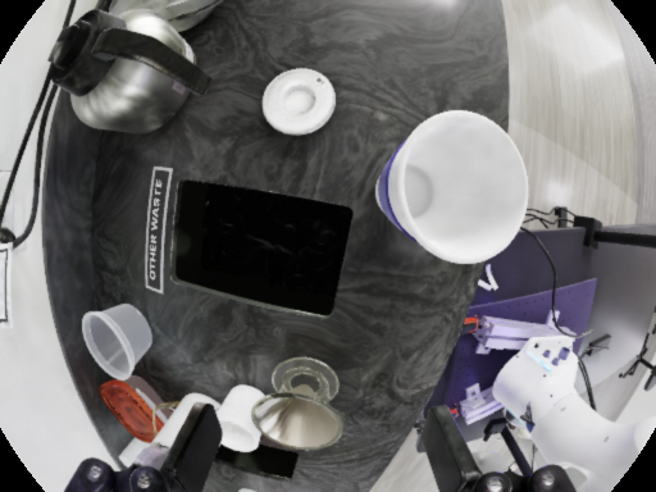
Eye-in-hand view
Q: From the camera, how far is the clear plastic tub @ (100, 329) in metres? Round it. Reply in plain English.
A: 0.30 metres from the camera.
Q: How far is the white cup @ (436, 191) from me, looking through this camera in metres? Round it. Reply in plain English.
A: Depth: 0.26 metres.
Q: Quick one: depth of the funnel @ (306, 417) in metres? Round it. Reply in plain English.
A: Looks like 0.29 metres.
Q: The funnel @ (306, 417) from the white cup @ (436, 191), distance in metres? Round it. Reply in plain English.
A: Roughly 0.32 metres.
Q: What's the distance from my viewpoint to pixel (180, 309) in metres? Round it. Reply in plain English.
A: About 0.32 metres.
